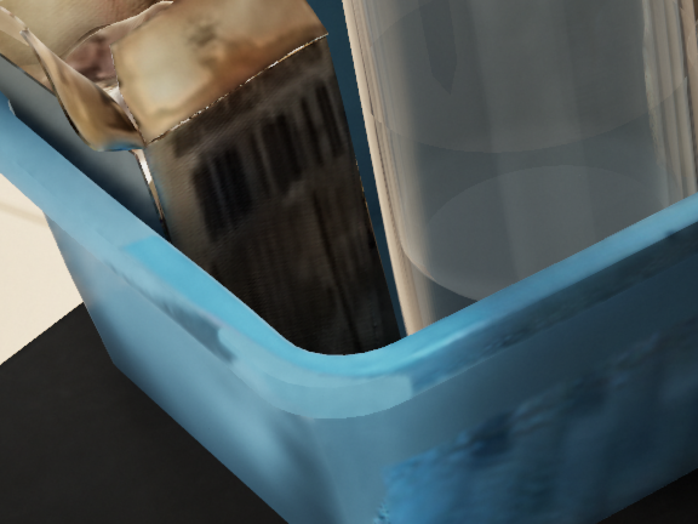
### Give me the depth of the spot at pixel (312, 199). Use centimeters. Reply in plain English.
Somewhere near 57 cm.

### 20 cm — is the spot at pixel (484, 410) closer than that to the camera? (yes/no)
No.

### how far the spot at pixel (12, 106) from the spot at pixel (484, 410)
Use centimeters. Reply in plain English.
The distance is about 11 cm.

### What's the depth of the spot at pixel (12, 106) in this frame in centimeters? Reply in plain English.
Close to 59 cm.

